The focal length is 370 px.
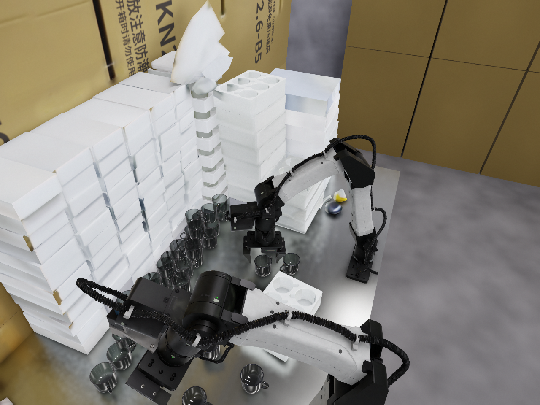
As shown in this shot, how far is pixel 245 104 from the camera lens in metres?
1.12

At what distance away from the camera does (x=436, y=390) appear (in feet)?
5.40

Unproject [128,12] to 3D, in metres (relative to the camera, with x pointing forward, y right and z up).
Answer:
(1.011, -0.384, 0.513)

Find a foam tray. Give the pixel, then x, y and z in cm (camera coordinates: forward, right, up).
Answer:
(309, 120), at (130.9, 13.7, 28.9)

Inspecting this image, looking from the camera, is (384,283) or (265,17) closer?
(265,17)

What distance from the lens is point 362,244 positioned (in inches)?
44.51

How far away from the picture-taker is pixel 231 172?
1308mm

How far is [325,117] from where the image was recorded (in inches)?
50.50

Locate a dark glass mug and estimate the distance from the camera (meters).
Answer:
(168, 267), 1.142 meters

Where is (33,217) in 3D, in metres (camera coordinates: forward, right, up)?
(0.690, -0.437, -0.028)

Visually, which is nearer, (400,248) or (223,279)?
(223,279)

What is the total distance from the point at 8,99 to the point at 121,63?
0.35 meters

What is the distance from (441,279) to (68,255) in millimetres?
1960

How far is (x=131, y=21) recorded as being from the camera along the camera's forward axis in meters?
1.03

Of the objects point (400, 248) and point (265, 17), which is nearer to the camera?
point (265, 17)

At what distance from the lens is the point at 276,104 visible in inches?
48.68

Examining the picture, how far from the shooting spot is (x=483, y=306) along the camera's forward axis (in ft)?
6.53

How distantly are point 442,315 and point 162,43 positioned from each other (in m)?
1.82

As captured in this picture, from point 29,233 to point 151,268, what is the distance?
479 millimetres
